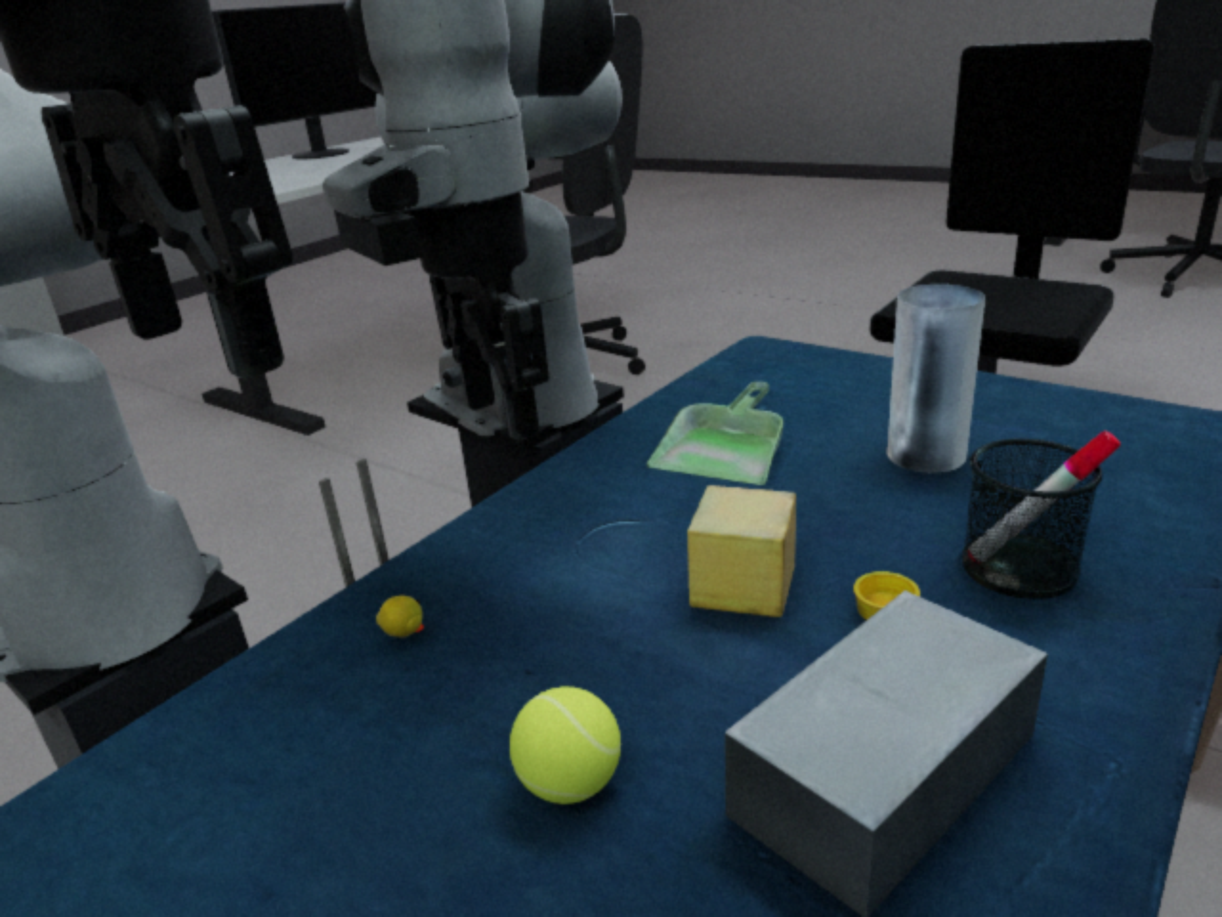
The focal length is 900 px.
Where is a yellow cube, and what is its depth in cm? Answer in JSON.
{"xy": [755, 553], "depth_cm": 66.1}
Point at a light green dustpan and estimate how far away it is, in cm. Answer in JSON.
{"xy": [730, 438], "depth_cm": 95.9}
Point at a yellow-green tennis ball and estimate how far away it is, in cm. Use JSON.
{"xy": [566, 725], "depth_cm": 51.0}
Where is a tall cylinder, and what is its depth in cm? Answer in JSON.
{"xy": [915, 417], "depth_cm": 84.3}
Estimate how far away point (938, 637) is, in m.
0.55
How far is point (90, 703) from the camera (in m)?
0.67
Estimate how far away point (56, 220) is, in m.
0.59
